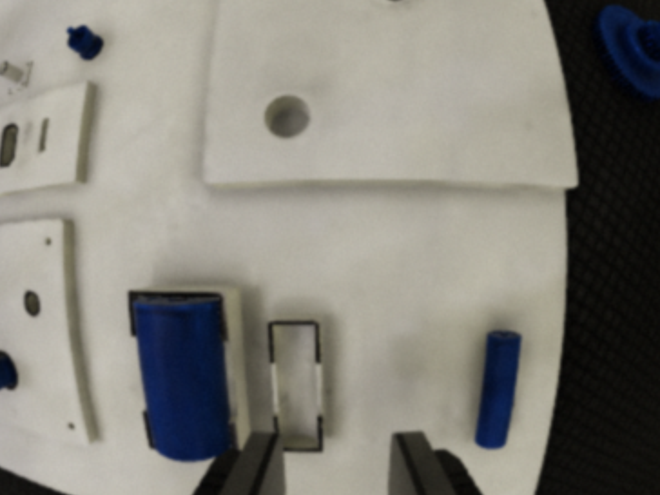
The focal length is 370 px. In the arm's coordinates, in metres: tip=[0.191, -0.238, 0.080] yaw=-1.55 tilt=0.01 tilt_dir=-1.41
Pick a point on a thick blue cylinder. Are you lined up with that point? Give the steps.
Thick blue cylinder: pixel (198, 368)
Where the gripper would land: (334, 377)
Error right in the picture ≈ -0.046 m
Error up in the picture ≈ 0.012 m
Picture right, in the arm's axes = (cos(yaw), sin(yaw)) = (cos(-1.55), sin(-1.55)) = (0.021, -1.000)
Picture up, in the arm's axes = (-sin(yaw), cos(yaw)) = (1.000, 0.021)
Move = error right × picture right + error up × picture up = -0.046 × (0.021, -1.000) + 0.012 × (1.000, 0.021) = (0.011, 0.046) m
New position = tip + move = (0.191, -0.238) + (0.011, 0.046) = (0.202, -0.192) m
Distance to move = √(0.011² + 0.046²) = 0.047 m
Lined up (within 0.02 m)? 0.047 ≥ 0.02, so no
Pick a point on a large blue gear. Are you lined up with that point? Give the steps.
Large blue gear: pixel (640, 84)
Where the gripper would land: (334, 377)
Error right in the picture ≈ 0.170 m
Error up in the picture ≈ 0.143 m
Picture right, in the arm's axes = (cos(yaw), sin(yaw)) = (cos(-1.55), sin(-1.55)) = (0.021, -1.000)
Picture up, in the arm's axes = (-sin(yaw), cos(yaw)) = (1.000, 0.021)
Move = error right × picture right + error up × picture up = 0.170 × (0.021, -1.000) + 0.143 × (1.000, 0.021) = (0.147, -0.167) m
New position = tip + move = (0.191, -0.238) + (0.147, -0.167) = (0.338, -0.405) m
Distance to move = √(0.147² + (-0.167)²) = 0.222 m
Lined up (within 0.02 m)? 0.222 ≥ 0.02, so no
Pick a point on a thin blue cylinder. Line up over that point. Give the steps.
Thin blue cylinder: pixel (495, 387)
Where the gripper would land: (334, 377)
Error right in the picture ≈ 0.064 m
Error up in the picture ≈ -0.003 m
Picture right, in the arm's axes = (cos(yaw), sin(yaw)) = (cos(-1.55), sin(-1.55)) = (0.021, -1.000)
Picture up, in the arm's axes = (-sin(yaw), cos(yaw)) = (1.000, 0.021)
Move = error right × picture right + error up × picture up = 0.064 × (0.021, -1.000) + (-0.003) × (1.000, 0.021) = (-0.002, -0.064) m
New position = tip + move = (0.191, -0.238) + (-0.002, -0.064) = (0.189, -0.302) m
Distance to move = √((-0.002)² + (-0.064)²) = 0.064 m
Lined up before the move (within 0.02 m)? 0.064 ≥ 0.02, so no
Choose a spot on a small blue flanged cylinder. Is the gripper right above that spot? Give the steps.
Small blue flanged cylinder: pixel (89, 44)
Where the gripper would land: (334, 377)
Error right in the picture ≈ -0.117 m
Error up in the picture ≈ 0.151 m
Picture right, in the arm's axes = (cos(yaw), sin(yaw)) = (cos(-1.55), sin(-1.55)) = (0.021, -1.000)
Picture up, in the arm's axes = (-sin(yaw), cos(yaw)) = (1.000, 0.021)
Move = error right × picture right + error up × picture up = -0.117 × (0.021, -1.000) + 0.151 × (1.000, 0.021) = (0.149, 0.120) m
New position = tip + move = (0.191, -0.238) + (0.149, 0.120) = (0.340, -0.118) m
Distance to move = √(0.149² + 0.120²) = 0.191 m
Lined up (within 0.02 m)? 0.191 ≥ 0.02, so no
